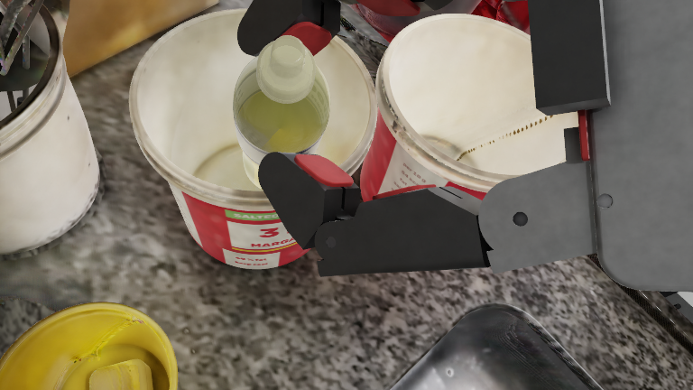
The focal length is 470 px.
[request] So how far is the thin utensil at pixel 32,18 from the spot at pixel 224,78?
[reply] ~6.0 inches
[request] The spot at pixel 224,78 or the thin utensil at pixel 32,18, farther from camera?
[reply] The spot at pixel 224,78, it's more distant.
[request] Distance of the spot at pixel 417,168 from the lens?
[reply] The depth is 15.2 inches.
[request] between the spot at pixel 448,121 and the spot at pixel 309,218 which is further from camera
[reply] The farther one is the spot at pixel 448,121.
